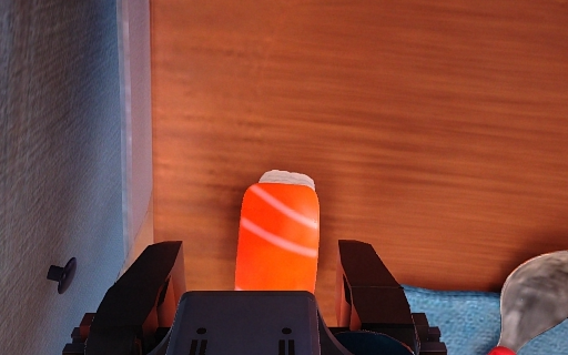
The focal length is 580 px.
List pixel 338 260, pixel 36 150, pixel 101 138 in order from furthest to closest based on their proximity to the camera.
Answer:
pixel 101 138 > pixel 36 150 > pixel 338 260

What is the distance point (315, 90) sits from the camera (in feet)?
0.672

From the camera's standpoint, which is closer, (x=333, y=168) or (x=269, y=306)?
(x=269, y=306)

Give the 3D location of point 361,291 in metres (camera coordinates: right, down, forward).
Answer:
(0.021, 0.031, 0.159)

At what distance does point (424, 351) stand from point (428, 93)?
95mm

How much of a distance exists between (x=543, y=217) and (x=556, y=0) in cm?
8.3

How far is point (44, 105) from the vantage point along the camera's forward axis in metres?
0.287

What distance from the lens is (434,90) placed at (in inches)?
8.08

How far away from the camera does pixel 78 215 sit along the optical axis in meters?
0.439

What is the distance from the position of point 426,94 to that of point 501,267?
0.082m

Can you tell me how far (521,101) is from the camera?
0.207 metres

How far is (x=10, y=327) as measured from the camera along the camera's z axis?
0.335m

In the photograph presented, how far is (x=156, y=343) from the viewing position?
15.3 centimetres

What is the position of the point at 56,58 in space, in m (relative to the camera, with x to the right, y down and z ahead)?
(-0.112, -0.059, 0.285)

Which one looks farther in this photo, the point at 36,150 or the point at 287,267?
the point at 36,150

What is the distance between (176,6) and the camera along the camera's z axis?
0.632 ft

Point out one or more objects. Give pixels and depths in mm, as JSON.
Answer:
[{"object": "salmon", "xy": [285, 240], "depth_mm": 197}]

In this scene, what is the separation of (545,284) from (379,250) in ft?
0.217
